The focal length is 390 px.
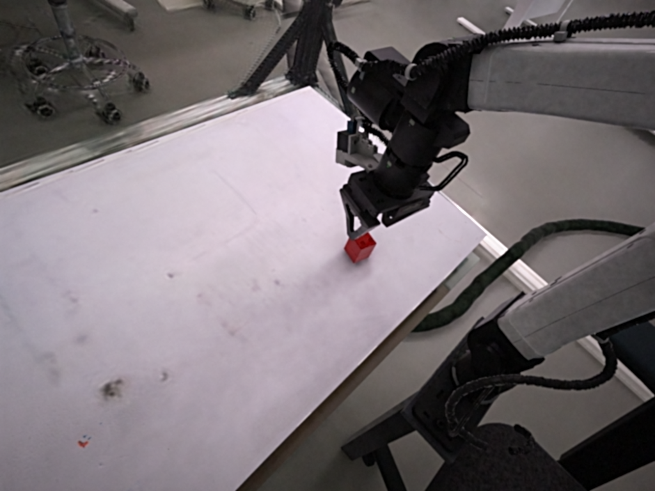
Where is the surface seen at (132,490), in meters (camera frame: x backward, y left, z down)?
(-0.387, 0.194, 0.244)

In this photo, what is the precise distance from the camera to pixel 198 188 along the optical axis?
24.63 inches

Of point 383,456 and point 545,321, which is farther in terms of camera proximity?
point 383,456

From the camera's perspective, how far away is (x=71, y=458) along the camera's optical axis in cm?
39.0

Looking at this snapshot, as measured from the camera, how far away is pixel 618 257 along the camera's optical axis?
305 millimetres

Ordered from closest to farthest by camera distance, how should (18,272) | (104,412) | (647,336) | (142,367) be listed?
(104,412) → (142,367) → (18,272) → (647,336)

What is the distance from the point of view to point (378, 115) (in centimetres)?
43.0

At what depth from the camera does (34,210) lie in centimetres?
53.7

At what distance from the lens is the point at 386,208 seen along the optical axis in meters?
0.463

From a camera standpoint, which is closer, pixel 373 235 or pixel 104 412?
pixel 104 412

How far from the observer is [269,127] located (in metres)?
0.753

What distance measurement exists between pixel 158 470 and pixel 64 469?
0.087 m

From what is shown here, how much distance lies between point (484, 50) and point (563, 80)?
0.065 meters

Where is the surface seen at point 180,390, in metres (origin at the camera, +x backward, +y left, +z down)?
(-0.449, 0.170, 0.168)

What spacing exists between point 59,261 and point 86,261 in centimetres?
3.2

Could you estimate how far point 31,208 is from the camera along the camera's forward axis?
53.8 centimetres

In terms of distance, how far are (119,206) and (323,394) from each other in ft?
1.303

